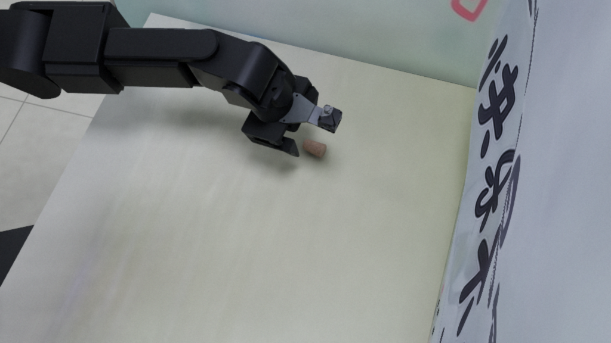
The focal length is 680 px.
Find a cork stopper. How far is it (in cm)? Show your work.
Location: (309, 146)
Edges: (302, 144), (325, 151)
Size in pixels = √((325 − 302)² + (151 − 144)²) = 24 px
Physical size ≈ 3.8 cm
Distance = focal length × physical size ÷ size in pixels = 680 × 3.8 ÷ 24 = 107.7 cm
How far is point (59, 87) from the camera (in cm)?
92.4
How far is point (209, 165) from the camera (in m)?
1.060
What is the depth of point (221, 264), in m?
0.980
